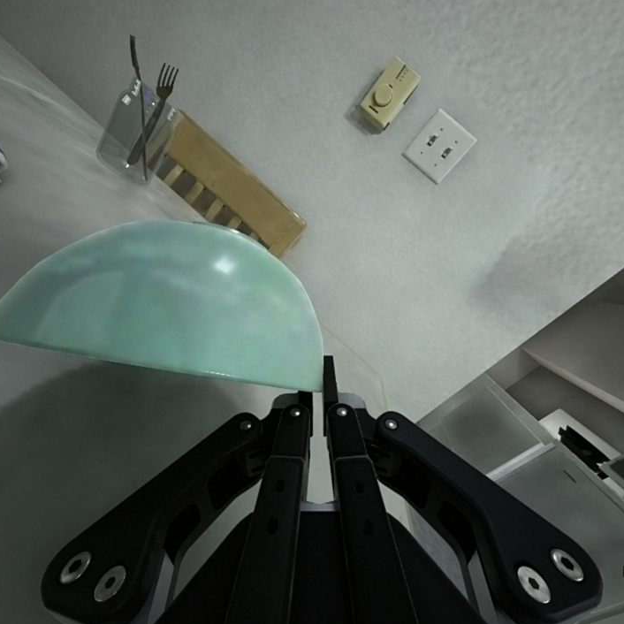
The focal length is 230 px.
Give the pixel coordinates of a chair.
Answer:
[213,172]

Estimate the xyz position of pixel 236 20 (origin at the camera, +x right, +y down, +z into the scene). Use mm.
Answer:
(-187, -737, 585)

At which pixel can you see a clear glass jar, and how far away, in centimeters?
(130, 141), 36.6 centimeters

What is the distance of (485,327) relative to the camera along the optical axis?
1.896 ft

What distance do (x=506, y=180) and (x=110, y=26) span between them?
1153mm

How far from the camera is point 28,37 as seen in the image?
74.0 cm

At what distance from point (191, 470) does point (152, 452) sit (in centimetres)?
9.2

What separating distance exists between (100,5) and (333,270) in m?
1.005

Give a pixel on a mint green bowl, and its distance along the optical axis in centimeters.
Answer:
[174, 275], 7.5 centimeters

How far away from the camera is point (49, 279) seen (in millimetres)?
72

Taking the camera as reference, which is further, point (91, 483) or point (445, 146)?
point (445, 146)

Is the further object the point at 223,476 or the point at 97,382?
the point at 97,382

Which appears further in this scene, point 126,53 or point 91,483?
point 126,53

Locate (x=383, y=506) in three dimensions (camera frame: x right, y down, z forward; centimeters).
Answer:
(1.9, 5.1, 6.0)

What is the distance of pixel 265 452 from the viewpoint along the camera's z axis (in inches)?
3.51

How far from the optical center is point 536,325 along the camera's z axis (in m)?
0.550

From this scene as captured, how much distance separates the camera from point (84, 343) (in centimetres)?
6.2

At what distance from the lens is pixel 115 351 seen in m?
0.062

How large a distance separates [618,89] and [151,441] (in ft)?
3.021

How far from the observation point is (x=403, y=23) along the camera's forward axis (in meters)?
0.504
